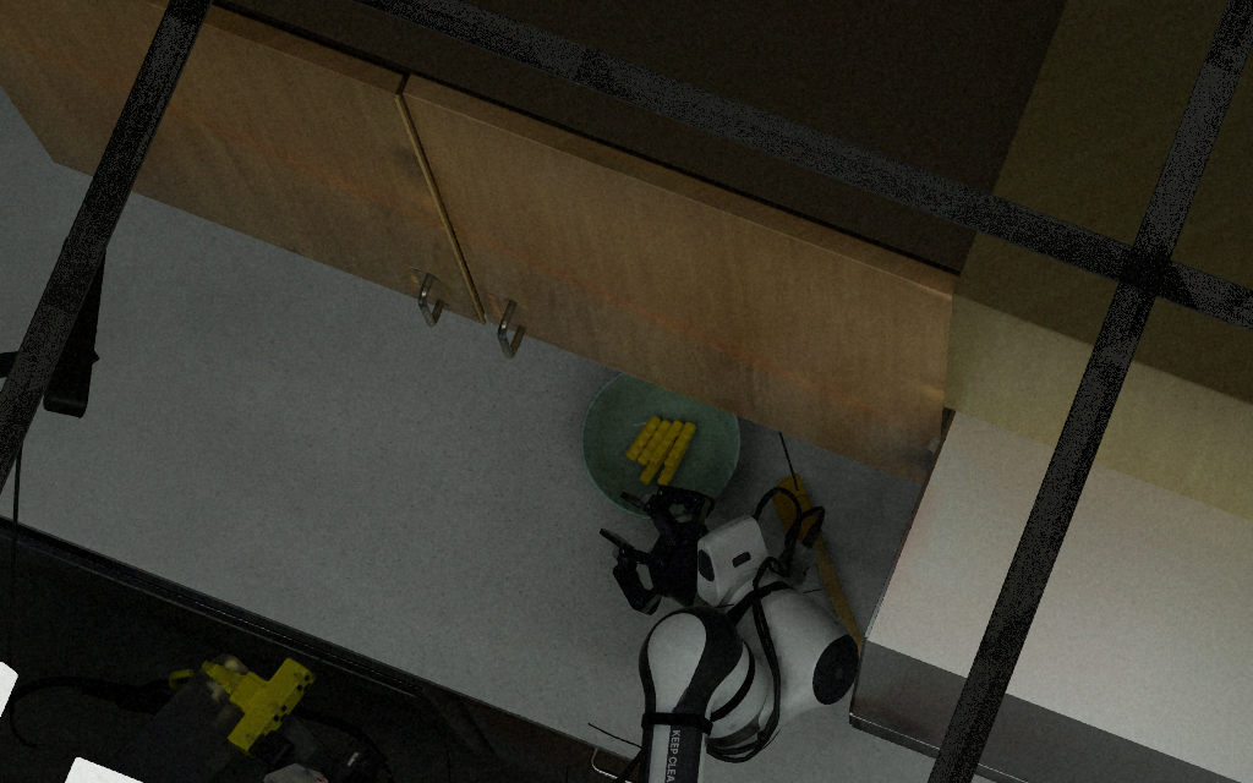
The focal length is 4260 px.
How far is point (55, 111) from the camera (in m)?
3.829
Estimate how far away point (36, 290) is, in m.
4.550
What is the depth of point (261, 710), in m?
4.424
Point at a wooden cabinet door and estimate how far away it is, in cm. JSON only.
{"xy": [526, 212], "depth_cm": 348.9}
